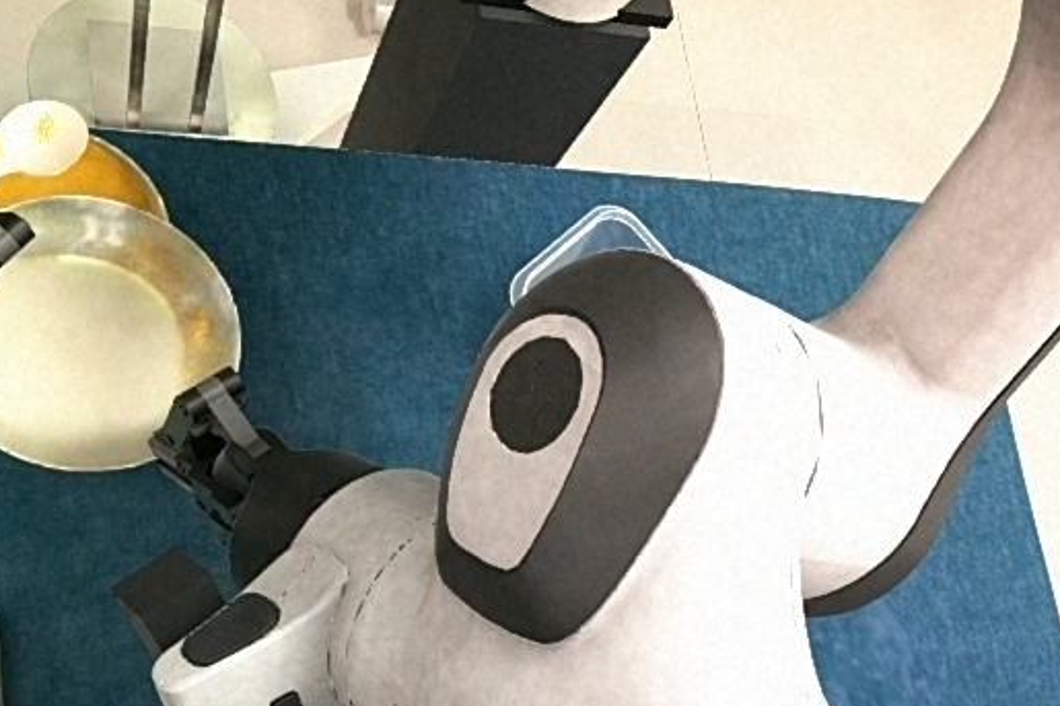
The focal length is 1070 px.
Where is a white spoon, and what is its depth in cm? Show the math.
Location: (62, 130)
Edges: (15, 109), (31, 176)
Apparent span = sqrt((31 - 15)**2 + (176 - 109)**2) = 69 px
Real span ~ 3.3 cm
Depth = focal length * real span / apparent span = 1070 * 3.3 / 69 = 51.2 cm
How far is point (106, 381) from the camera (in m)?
0.516
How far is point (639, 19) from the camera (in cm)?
81.2
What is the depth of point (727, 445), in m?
0.270
